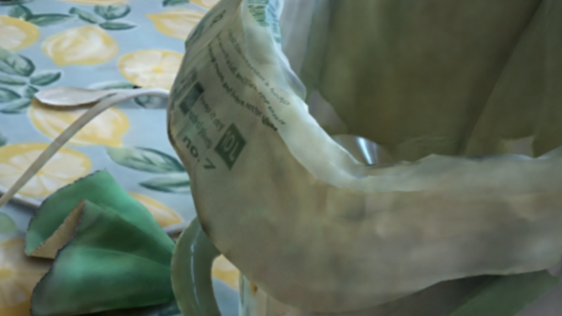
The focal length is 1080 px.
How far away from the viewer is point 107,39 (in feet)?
2.95

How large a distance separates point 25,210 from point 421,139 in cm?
24.8

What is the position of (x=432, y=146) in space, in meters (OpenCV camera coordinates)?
(0.082, -0.006, 0.594)

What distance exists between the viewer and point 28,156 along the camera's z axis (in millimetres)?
719

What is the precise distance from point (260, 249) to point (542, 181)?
3.62 inches

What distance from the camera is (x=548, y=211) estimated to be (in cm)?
31.9

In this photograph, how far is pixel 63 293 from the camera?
55.6cm

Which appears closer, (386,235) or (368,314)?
(386,235)

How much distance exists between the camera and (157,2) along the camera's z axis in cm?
98.5

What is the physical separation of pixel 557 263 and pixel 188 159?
0.14 meters

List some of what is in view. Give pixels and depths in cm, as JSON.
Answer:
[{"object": "spoon", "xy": [78, 94], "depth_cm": 80.0}, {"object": "green cloth", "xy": [103, 246], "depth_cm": 59.9}]

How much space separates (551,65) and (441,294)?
0.19 m

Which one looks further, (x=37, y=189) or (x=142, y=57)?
(x=142, y=57)

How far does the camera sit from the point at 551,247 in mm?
329

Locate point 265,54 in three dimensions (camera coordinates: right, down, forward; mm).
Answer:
(-6, -38, 400)

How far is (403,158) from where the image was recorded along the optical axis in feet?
1.97

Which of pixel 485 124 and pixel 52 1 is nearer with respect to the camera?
pixel 485 124

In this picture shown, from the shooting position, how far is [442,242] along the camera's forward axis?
321 mm
